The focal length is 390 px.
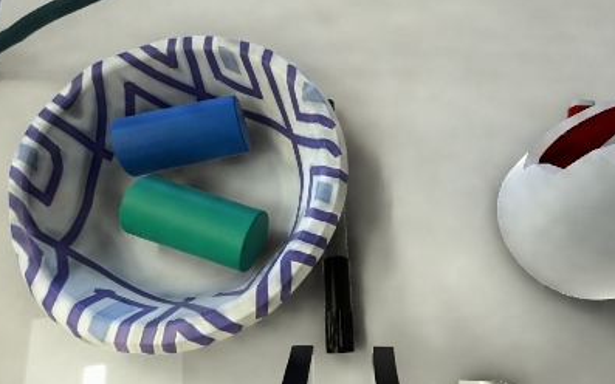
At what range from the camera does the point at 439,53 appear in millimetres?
234

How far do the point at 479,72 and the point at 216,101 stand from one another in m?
0.151

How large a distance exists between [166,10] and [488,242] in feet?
0.793

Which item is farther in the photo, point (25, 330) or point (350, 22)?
point (350, 22)

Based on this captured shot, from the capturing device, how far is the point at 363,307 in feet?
0.599

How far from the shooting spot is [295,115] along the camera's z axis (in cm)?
19.6

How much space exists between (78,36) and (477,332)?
28.7cm

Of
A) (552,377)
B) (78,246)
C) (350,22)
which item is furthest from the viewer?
(350,22)

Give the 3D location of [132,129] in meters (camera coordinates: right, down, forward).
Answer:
(-0.080, -0.029, 0.195)

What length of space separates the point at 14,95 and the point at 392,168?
8.79 inches

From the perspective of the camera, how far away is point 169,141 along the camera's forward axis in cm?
19.4

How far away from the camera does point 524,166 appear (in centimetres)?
16.2

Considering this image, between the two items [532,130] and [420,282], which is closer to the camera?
[420,282]

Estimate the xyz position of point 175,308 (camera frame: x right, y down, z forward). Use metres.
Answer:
(-0.054, 0.049, 0.170)

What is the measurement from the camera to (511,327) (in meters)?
0.171

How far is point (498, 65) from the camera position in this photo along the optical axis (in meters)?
0.226

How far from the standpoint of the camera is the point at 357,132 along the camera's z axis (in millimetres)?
219
